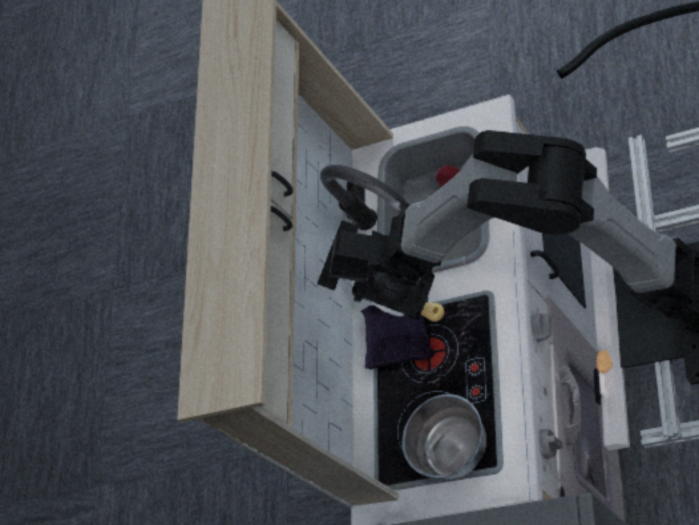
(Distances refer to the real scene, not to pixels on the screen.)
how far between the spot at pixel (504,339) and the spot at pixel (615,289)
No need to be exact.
0.2 m or so.
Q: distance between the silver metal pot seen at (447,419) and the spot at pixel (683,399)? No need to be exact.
About 0.7 m apart.
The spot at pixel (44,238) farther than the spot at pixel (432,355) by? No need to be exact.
Around 1.5 m deeper.
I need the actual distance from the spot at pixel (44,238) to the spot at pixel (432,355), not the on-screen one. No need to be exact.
Just about 1.7 m.
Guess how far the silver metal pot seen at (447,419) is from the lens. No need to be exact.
Estimated at 1.8 m.
